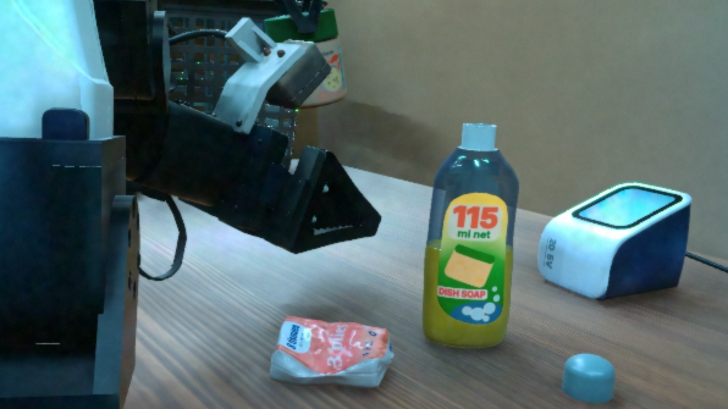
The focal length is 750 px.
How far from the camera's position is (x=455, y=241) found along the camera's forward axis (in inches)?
20.46

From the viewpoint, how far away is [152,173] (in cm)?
45.7

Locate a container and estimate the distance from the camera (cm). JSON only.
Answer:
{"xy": [456, 242], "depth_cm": 52.0}

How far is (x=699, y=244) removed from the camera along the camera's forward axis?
0.865 metres

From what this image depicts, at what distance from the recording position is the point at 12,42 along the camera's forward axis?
204mm

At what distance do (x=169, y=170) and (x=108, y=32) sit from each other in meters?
0.111

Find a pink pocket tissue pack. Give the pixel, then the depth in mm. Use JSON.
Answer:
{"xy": [364, 357], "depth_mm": 457}

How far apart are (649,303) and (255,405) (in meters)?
0.388

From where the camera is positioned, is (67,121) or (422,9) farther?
(422,9)

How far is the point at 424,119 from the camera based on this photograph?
1224 millimetres

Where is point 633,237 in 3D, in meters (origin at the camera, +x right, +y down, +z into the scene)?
(0.232, 0.028, 0.651)

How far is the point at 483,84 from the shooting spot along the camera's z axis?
1112mm

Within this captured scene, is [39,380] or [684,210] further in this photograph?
[684,210]

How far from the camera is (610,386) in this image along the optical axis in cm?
46.2

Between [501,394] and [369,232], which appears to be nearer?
[501,394]

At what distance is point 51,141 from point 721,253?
0.805 metres

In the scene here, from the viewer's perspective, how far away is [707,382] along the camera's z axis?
49.9cm

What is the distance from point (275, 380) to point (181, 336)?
0.346 feet

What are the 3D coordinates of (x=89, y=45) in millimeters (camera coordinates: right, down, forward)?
(-81, -47, 224)

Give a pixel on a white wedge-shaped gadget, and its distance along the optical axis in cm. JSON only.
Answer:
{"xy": [637, 235], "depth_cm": 65.3}
